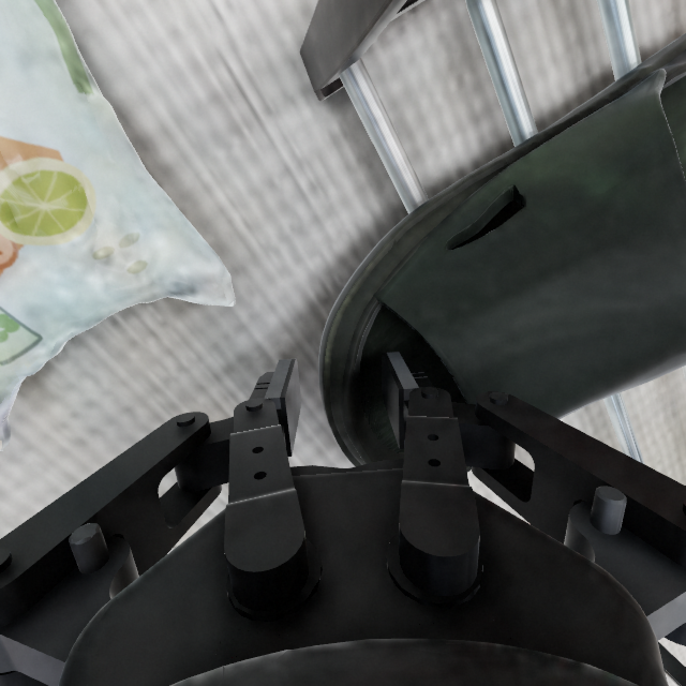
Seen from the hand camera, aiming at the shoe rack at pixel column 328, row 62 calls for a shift up.
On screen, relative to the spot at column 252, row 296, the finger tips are lower.
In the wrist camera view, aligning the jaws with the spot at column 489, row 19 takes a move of 2.2 inches right and 5.3 inches up.
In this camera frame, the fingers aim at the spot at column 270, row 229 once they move up.
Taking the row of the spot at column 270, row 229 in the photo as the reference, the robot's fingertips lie below it.
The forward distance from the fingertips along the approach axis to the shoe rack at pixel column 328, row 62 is 0.7 inches.
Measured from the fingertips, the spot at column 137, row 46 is 5.7 inches away.
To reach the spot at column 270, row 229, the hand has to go left.
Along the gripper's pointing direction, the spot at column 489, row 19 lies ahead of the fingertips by 1.3 inches.
